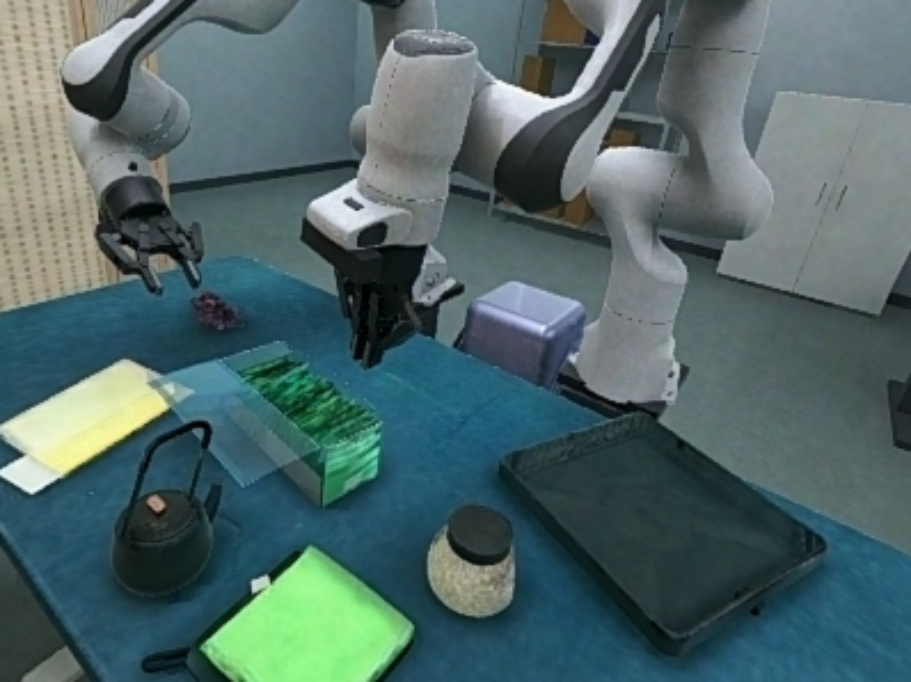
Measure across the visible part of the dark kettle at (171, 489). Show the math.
Real span ≈ 16.4 cm
Endpoints: (152, 594), (184, 423)
Span in pixels = √((184 − 152)² + (594 − 423)²) = 174 px
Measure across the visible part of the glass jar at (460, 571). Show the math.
Real span ≈ 8.4 cm
Endpoints: (428, 560), (512, 589)
Span in pixels = √((512 − 428)² + (589 − 560)²) = 89 px
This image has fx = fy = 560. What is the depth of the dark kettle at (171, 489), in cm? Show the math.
Depth = focal length × real span / span in pixels = 560 × 16.4 / 174 = 52.8 cm
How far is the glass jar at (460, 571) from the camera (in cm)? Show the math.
Depth = focal length × real span / span in pixels = 560 × 8.4 / 89 = 52.9 cm
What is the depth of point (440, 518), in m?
0.665
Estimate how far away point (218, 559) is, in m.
0.586
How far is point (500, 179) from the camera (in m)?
0.508
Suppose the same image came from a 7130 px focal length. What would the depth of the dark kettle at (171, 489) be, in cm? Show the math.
Depth = focal length × real span / span in pixels = 7130 × 16.4 / 174 = 672.0 cm
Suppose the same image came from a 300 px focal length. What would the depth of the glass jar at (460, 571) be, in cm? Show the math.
Depth = focal length × real span / span in pixels = 300 × 8.4 / 89 = 28.3 cm
